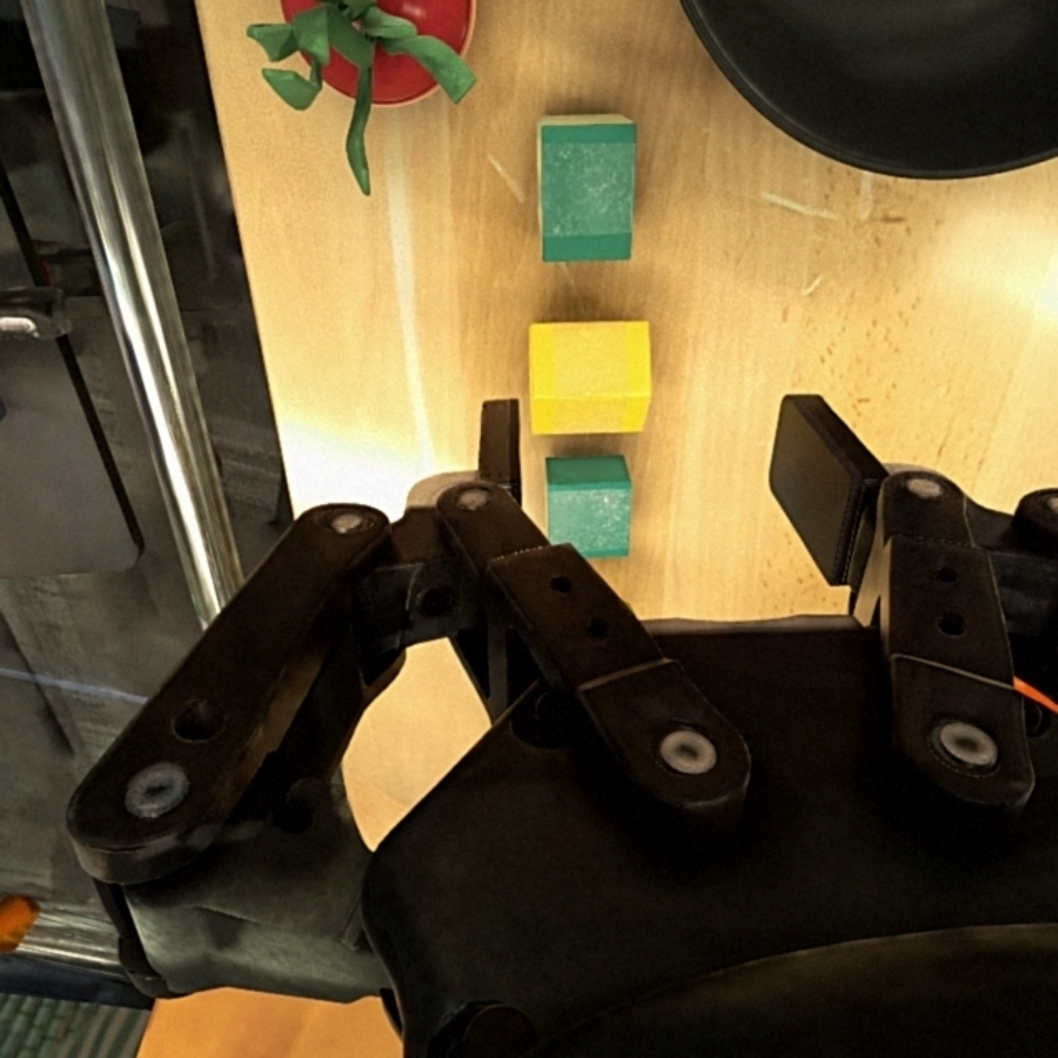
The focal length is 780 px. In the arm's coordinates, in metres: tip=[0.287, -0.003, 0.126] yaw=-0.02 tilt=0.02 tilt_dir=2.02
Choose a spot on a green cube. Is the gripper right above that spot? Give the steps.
Green cube: at (580, 207)
Spot straight below the gripper: (586, 279)
Offset right in the picture: about -0.007 m
Offset up in the picture: about 0.031 m
Picture right, in the arm's axes = (cos(yaw), sin(yaw)) = (cos(-0.02), sin(-0.02)) = (1.000, -0.020)
Picture up, in the arm's axes = (-sin(yaw), cos(yaw)) = (0.020, 1.000)
Move = offset right * picture right + offset up * picture up = -0.007 * (1.000, -0.020) + 0.031 * (0.020, 1.000) = (-0.006, 0.031) m
Target = tip + move = (0.287, -0.003) + (-0.006, 0.031) = (0.281, 0.028) m
Distance to move = sqrt((-0.006)^2 + 0.031^2) = 0.032 m
Lined up (within 0.02 m)? 0.032 >= 0.02, so no
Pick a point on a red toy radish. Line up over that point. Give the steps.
Red toy radish: at (361, 58)
Spot straight below the gripper: (586, 279)
Offset right in the picture: about -0.060 m
Offset up in the picture: about 0.069 m
Picture right, in the arm's axes = (cos(yaw), sin(yaw)) = (cos(-0.02), sin(-0.02)) = (1.000, -0.020)
Picture up, in the arm's axes = (-sin(yaw), cos(yaw)) = (0.020, 1.000)
Move = offset right * picture right + offset up * picture up = -0.060 * (1.000, -0.020) + 0.069 * (0.020, 1.000) = (-0.059, 0.070) m
Target = tip + move = (0.287, -0.003) + (-0.059, 0.070) = (0.228, 0.067) m
Distance to move = sqrt((-0.059)^2 + 0.070^2) = 0.092 m
Lined up already (within 0.02 m)? 0.092 >= 0.02, so no
